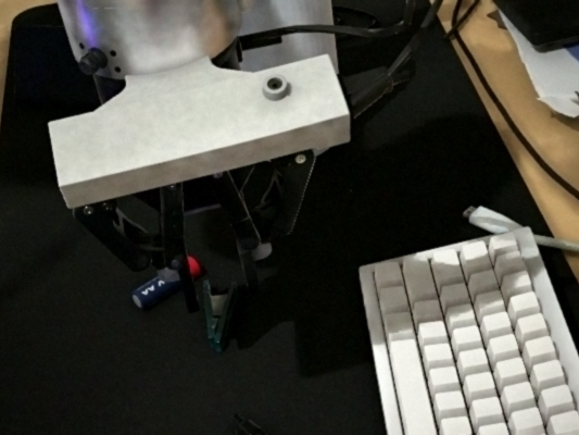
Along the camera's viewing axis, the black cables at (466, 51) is nine hundred sixty-five millimetres out.
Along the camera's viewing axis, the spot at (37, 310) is seven hundred seventy-two millimetres out.
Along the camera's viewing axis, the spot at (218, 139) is four hundred ninety-one millimetres out.
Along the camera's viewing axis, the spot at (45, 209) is eight hundred sixty-two millimetres out.
